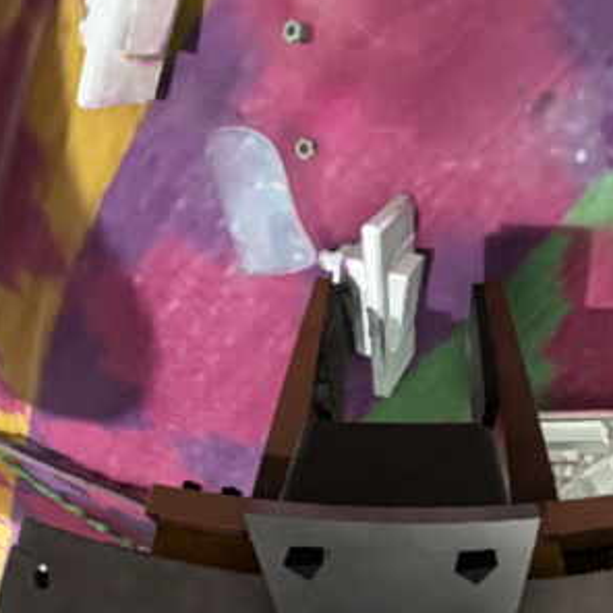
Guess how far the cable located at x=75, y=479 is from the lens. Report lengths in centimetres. 24.3 centimeters
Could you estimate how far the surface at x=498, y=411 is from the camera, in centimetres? 9.4 centimeters
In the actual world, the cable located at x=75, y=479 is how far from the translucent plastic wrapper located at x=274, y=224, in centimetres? 20.2 centimeters
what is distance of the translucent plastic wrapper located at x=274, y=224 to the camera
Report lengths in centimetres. 13.5 centimeters
